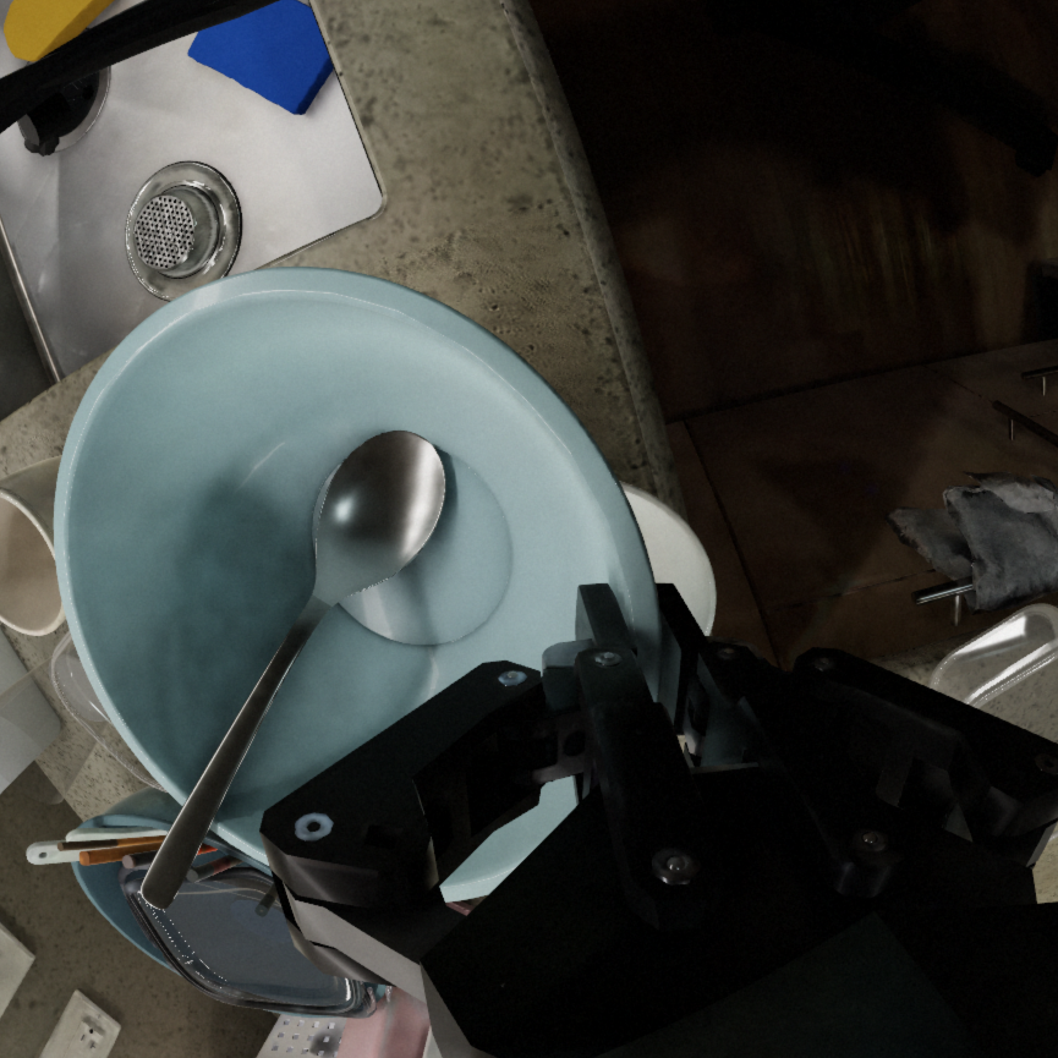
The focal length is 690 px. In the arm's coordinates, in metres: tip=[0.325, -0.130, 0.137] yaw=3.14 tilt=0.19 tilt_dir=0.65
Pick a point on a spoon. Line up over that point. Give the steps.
Spoon: pixel (354, 540)
Where the gripper would land: (614, 421)
Offset right in the picture ≈ -0.090 m
Offset up in the picture ≈ -0.008 m
Picture right, in the arm's axes = (cos(yaw), sin(yaw)) = (cos(3.14), sin(3.14)) = (-1.000, 0.002)
Picture up, in the arm's axes = (-sin(yaw), cos(yaw)) = (-0.002, -1.000)
Move = offset right × picture right + offset up × picture up = -0.090 × (-1.000, 0.002) + (-0.008) × (-0.002, -1.000) = (0.090, 0.008) m
Target = tip + move = (0.325, -0.130) + (0.090, 0.008) = (0.415, -0.122) m
Distance to move = √(0.090² + 0.008²) = 0.090 m
Already lined up (within 0.02 m)? 0.090 ≥ 0.02, so no
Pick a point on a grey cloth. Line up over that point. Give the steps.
Grey cloth: pixel (1031, 549)
Where the gripper would land: (614, 421)
Offset right in the picture ≈ 0.329 m
Offset up in the picture ≈ -0.090 m
Picture right, in the arm's axes = (cos(yaw), sin(yaw)) = (cos(3.14), sin(3.14)) = (-1.000, 0.002)
Picture up, in the arm's axes = (-sin(yaw), cos(yaw)) = (-0.002, -1.000)
Move = offset right × picture right + offset up × picture up = 0.329 × (-1.000, 0.002) + (-0.090) × (-0.002, -1.000) = (-0.329, 0.091) m
Target = tip + move = (0.325, -0.130) + (-0.329, 0.091) = (-0.004, -0.039) m
Distance to move = √((-0.329)² + 0.091²) = 0.341 m
Already lined up (within 0.02 m)? 0.341 ≥ 0.02, so no
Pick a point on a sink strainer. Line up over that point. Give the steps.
Sink strainer: pixel (198, 231)
Where the gripper would land: (614, 421)
Offset right in the picture ≈ -0.296 m
Offset up in the picture ≈ 0.113 m
Picture right, in the arm's axes = (cos(yaw), sin(yaw)) = (cos(3.14), sin(3.14)) = (-1.000, 0.002)
Picture up, in the arm's axes = (-sin(yaw), cos(yaw)) = (-0.002, -1.000)
Move = offset right × picture right + offset up × picture up = -0.296 × (-1.000, 0.002) + 0.113 × (-0.002, -1.000) = (0.296, -0.114) m
Target = tip + move = (0.325, -0.130) + (0.296, -0.114) = (0.621, -0.244) m
Distance to move = √(0.296² + (-0.114)²) = 0.317 m
Already lined up (within 0.02 m)? 0.317 ≥ 0.02, so no
